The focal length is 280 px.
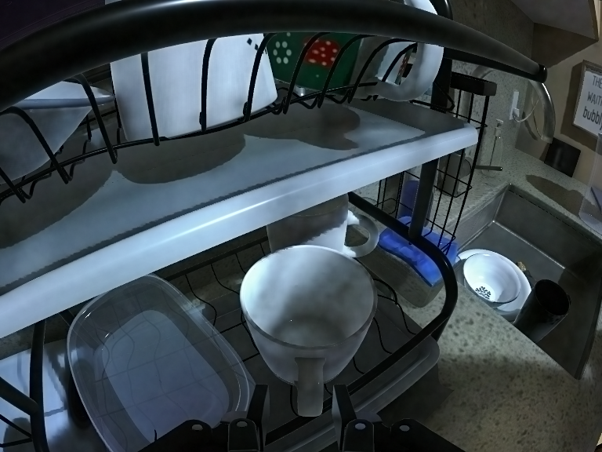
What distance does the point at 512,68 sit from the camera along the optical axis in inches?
4.88

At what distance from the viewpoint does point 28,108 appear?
5.2 cm

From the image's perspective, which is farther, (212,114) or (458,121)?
(458,121)

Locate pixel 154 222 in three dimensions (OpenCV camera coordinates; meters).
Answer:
(-0.066, -0.002, 0.113)

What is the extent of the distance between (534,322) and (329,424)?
0.402 m

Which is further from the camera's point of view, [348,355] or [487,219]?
[487,219]

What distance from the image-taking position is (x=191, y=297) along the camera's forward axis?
0.407 metres

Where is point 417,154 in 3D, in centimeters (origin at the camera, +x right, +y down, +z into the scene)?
(5.6, -3.5, 12.3)

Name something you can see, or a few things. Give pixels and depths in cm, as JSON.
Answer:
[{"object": "black dish rack", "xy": [89, 27], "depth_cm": 2.1}, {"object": "white mug", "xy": [307, 300], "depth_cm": 28.4}]

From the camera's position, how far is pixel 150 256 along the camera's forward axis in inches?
2.85

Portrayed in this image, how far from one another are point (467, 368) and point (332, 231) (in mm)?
256

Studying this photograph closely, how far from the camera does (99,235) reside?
0.106 meters

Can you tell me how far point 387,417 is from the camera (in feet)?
0.780

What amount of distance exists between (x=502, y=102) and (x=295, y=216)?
35.42 inches

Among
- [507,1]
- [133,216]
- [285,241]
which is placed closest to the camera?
[133,216]

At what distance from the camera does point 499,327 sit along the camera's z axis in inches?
12.67

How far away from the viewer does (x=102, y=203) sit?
0.424 ft

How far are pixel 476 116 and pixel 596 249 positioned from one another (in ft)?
1.775
